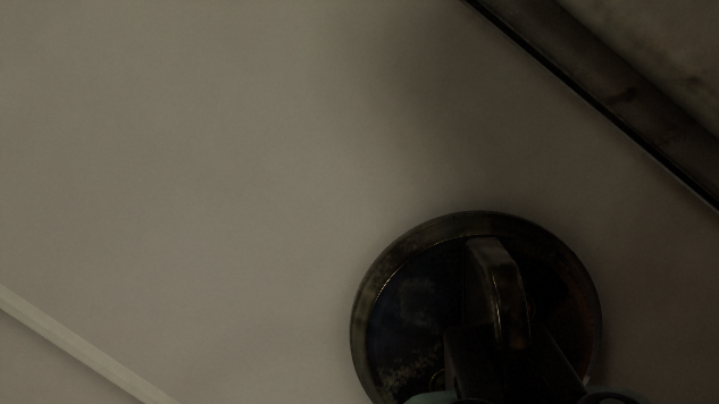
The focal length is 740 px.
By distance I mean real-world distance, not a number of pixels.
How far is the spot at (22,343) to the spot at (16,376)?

Roughly 1.0 centimetres in a straight line.

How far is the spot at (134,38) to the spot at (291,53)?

Roughly 3.6 centimetres in a straight line.

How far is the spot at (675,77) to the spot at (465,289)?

Roughly 6.5 centimetres in a straight line.

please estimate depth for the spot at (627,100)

Estimated at 17.3 centimetres.

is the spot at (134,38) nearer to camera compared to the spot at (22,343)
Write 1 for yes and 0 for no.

1

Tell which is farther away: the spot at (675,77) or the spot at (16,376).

The farther one is the spot at (16,376).

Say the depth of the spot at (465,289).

Estimated at 17.2 centimetres.

